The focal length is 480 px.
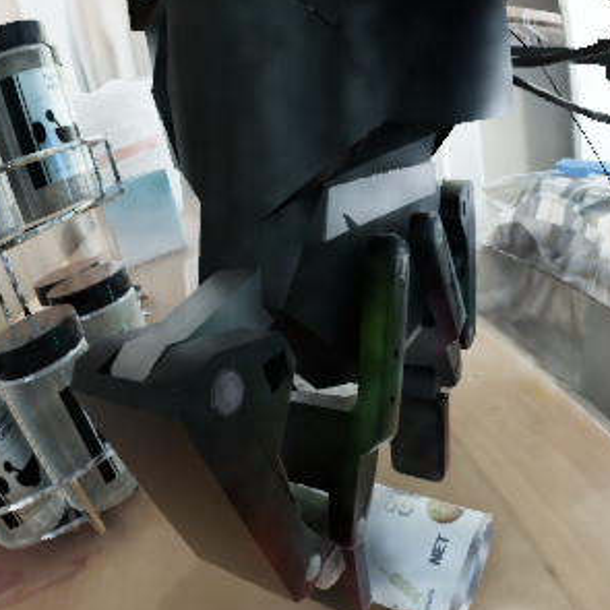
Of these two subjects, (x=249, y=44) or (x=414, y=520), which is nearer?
(x=249, y=44)

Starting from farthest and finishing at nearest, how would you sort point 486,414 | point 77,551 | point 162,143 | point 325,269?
point 162,143 → point 486,414 → point 77,551 → point 325,269

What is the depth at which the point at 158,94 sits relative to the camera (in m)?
0.085

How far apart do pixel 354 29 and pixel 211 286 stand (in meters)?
0.046

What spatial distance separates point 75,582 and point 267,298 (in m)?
0.185

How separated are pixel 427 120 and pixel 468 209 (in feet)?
0.293

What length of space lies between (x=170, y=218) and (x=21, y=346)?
579mm

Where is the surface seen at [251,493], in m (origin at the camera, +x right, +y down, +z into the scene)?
(-0.008, 0.027, 0.066)

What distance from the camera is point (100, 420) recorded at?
0.069m

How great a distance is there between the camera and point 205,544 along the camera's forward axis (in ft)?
0.273

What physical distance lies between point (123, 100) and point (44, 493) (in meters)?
0.954

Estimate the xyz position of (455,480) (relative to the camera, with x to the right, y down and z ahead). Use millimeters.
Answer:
(71, 78, 204)

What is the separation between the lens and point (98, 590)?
0.558 ft

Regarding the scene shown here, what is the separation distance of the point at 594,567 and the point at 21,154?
0.279m

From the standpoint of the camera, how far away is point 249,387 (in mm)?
64

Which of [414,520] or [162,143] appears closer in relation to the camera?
[414,520]

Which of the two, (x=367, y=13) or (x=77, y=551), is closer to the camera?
(x=367, y=13)

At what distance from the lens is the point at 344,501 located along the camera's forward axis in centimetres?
9.5

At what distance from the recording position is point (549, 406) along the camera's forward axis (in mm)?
243

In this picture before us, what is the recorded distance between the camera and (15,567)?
0.186 metres

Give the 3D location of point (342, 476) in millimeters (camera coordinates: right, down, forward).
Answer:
(8, 35, 96)

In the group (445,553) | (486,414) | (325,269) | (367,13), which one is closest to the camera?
(367,13)

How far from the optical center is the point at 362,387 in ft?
0.307
